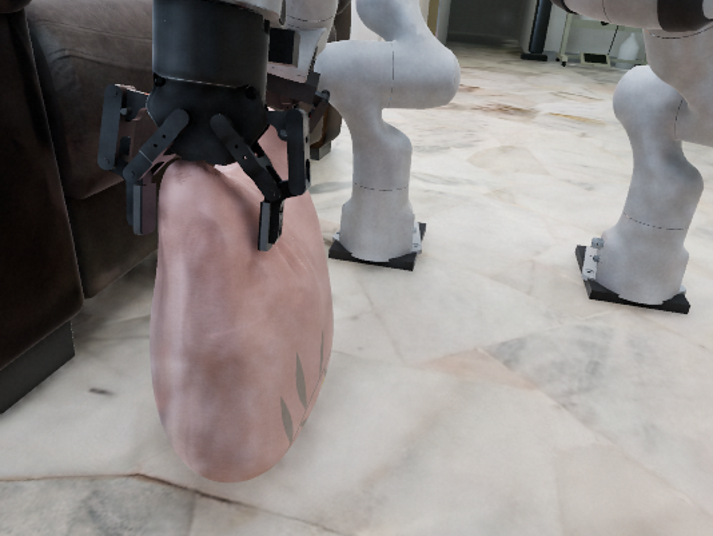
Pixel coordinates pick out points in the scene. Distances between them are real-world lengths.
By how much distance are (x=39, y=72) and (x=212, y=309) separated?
396 millimetres

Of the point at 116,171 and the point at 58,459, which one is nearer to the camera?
the point at 116,171

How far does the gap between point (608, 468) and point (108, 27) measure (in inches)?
31.83

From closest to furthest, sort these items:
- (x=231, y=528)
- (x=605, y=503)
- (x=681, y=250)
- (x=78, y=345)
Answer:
(x=231, y=528) < (x=605, y=503) < (x=78, y=345) < (x=681, y=250)

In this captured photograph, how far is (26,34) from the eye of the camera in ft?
1.794

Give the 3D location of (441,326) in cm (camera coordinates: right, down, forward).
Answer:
(13.9, 9.6, 82.9)

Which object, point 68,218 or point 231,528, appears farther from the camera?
point 68,218

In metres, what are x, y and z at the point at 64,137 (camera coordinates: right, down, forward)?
(-0.337, -0.152, 0.607)

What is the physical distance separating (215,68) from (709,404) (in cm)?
75.3

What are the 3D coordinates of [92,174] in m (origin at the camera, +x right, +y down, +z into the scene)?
(-0.321, -0.114, 0.638)

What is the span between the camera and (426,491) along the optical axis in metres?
0.553

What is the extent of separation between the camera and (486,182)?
150.3 cm

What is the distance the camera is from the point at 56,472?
561 mm

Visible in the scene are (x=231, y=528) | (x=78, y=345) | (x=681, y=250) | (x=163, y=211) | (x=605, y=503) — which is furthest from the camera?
(x=681, y=250)

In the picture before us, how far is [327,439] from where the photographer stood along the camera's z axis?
61.3 cm

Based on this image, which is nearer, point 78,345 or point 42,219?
point 42,219

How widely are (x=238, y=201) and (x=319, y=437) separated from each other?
1.136 feet

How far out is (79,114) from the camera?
1.967 ft

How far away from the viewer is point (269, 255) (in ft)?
1.332

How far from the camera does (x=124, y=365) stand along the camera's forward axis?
71.7 cm

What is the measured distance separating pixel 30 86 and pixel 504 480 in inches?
26.43

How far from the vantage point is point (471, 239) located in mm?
1135

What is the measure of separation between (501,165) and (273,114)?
1441 millimetres
